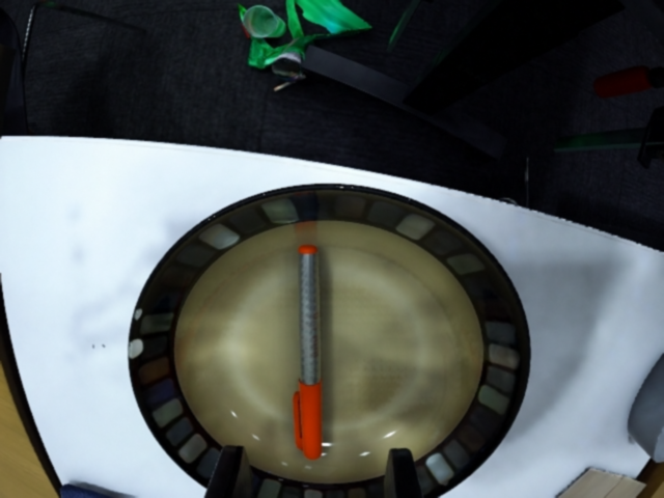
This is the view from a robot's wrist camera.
**Question:** Tell me the distance from the viewpoint to pixel x=526, y=360. Answer in m. Digits only.
**Answer:** 0.14

**Question:** Tell me the distance from the viewpoint to pixel x=164, y=389. Answer in m. Digits only.
**Answer:** 0.16

**Question:** Tell me the distance from the viewpoint to pixel x=340, y=311. Answer in m. Digits only.
**Answer:** 0.18

**Question:** Tell me the distance from the viewpoint to pixel x=289, y=314. Answer in m. Digits only.
**Answer:** 0.18

**Question:** Tell me the distance from the viewpoint to pixel x=339, y=263. Answer in m. Digits only.
**Answer:** 0.17

